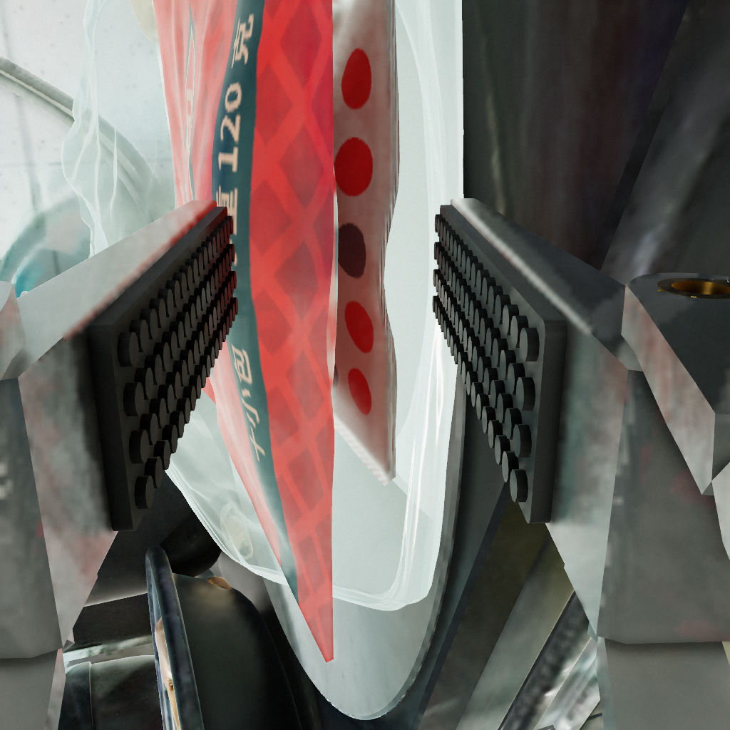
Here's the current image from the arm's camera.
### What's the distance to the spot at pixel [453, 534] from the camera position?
18.1 cm

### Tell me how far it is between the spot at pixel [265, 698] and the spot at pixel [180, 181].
24.2 cm

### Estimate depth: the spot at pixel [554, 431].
6.9 cm

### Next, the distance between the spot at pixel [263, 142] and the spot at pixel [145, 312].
8.1 cm

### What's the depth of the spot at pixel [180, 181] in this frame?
30.3 cm

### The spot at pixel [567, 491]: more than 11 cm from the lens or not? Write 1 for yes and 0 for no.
0

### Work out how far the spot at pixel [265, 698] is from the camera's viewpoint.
36.6 cm

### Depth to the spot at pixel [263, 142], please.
14.6 cm

